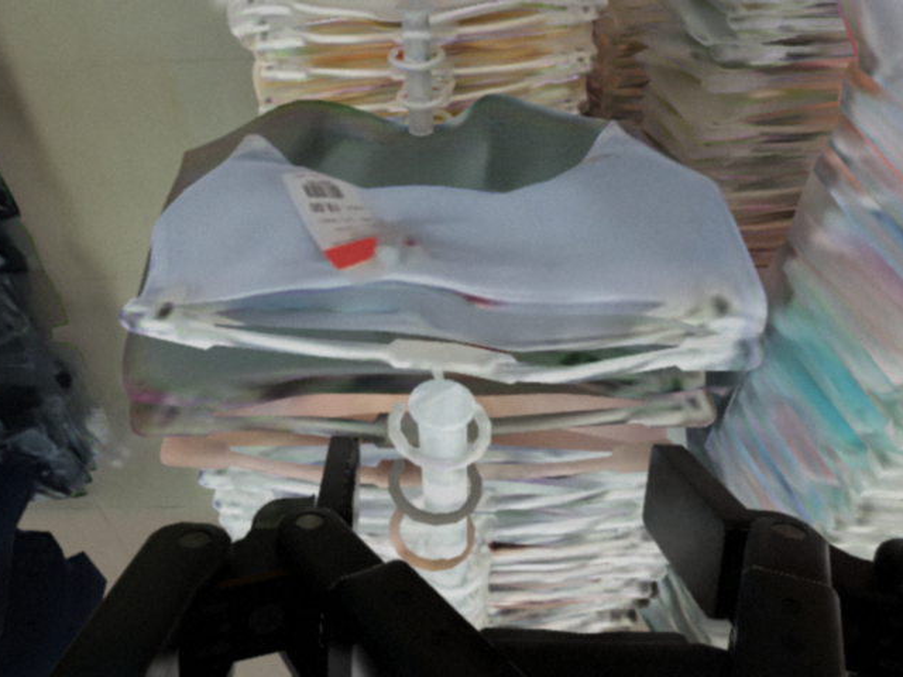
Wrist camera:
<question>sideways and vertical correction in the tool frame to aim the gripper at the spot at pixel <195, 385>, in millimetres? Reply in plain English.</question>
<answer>To line the gripper up with the spot at pixel <195, 385> in its own frame, it should move 126 mm left and 40 mm down.</answer>
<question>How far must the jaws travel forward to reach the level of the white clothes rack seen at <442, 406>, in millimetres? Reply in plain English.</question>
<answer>The white clothes rack seen at <442, 406> lies ahead of the gripper tips, along the gripper axis, by 89 mm.</answer>
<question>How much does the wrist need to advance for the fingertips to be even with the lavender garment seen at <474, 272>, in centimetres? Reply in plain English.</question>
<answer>The fingertips would come level with the lavender garment seen at <474, 272> after a forward move of 18.0 cm.</answer>
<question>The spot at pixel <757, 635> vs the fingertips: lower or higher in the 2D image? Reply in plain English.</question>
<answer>In the 2D image, the spot at pixel <757, 635> appears lower than the fingertips.</answer>
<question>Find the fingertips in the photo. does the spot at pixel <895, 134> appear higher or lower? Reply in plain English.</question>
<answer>The spot at pixel <895, 134> is higher in the photo.</answer>
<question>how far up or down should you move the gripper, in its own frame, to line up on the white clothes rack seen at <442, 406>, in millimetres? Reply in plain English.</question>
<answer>In the end effector's frame, the vertical correction needed to align with the white clothes rack seen at <442, 406> is 19 mm down.</answer>
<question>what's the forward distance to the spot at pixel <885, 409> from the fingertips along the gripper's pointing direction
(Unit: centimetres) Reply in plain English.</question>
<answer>The approach-axis offset between the TCP and the spot at pixel <885, 409> is 19.2 cm.</answer>
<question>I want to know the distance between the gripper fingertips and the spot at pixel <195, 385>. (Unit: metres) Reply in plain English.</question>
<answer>The gap between the jaw tips and the spot at pixel <195, 385> is about 0.218 m.</answer>
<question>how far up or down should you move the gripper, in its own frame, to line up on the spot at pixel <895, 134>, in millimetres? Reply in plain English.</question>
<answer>In the tool frame, the vertical correction needed to align with the spot at pixel <895, 134> is 82 mm up.</answer>
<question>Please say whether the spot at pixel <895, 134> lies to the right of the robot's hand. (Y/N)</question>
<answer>Y</answer>
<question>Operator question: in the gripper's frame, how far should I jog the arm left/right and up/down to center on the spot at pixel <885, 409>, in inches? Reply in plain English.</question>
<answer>The alignment correction needed for the spot at pixel <885, 409> in the tool frame is 9.5 in right and 2.4 in down.</answer>
